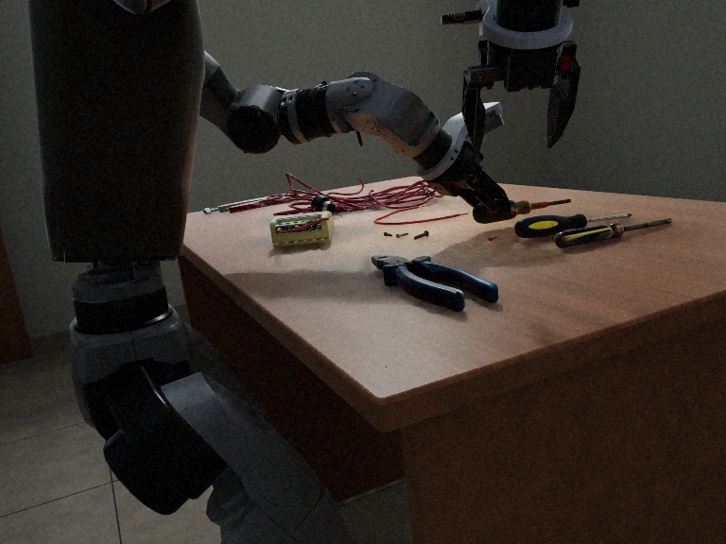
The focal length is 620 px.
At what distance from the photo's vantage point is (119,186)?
1.719 feet

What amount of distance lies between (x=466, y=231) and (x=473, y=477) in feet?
1.35

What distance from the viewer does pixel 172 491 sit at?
52.7cm

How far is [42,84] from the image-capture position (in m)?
0.49

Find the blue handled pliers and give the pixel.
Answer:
[415, 280]

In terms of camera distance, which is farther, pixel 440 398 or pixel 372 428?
pixel 372 428

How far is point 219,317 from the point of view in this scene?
4.249ft

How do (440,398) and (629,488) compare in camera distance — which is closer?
(440,398)

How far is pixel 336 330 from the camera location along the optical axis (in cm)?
47.7

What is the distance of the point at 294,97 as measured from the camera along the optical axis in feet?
2.40

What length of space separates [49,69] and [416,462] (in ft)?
1.33

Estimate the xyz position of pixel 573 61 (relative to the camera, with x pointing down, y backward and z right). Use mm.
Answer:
(-170, -505, 170)

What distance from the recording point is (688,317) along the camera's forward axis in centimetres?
45.5

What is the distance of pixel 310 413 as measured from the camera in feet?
4.68

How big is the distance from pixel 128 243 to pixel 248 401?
318mm

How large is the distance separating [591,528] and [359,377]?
0.790ft

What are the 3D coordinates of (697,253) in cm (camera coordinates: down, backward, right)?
(-1.7, -57.2, 30.6)

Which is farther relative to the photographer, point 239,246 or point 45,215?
point 239,246
